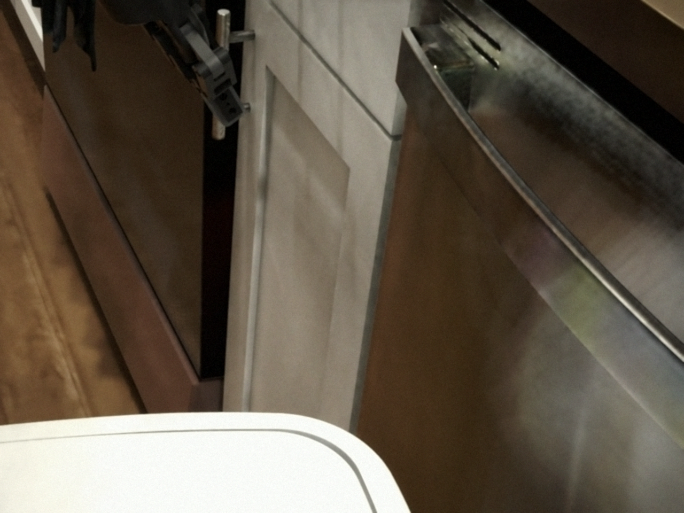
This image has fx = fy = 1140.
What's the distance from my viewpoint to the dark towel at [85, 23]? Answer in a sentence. The distance from the camera to the dark towel at [85, 23] comes out to 127.5 centimeters.
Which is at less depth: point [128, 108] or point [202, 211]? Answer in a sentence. Of point [128, 108] and point [202, 211], the shallower in depth is point [202, 211].
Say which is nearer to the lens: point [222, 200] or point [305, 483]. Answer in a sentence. Weighing point [222, 200] against point [305, 483] for camera distance, the nearer is point [305, 483].
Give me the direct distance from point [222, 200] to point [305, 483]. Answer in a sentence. Point [222, 200] and point [305, 483] are 51.2 centimeters apart.
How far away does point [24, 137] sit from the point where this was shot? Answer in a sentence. From where the picture was taken, point [24, 137] is about 209.9 centimeters away.
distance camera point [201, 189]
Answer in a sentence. In camera coordinates, point [201, 189] has a depth of 116.3 centimeters.
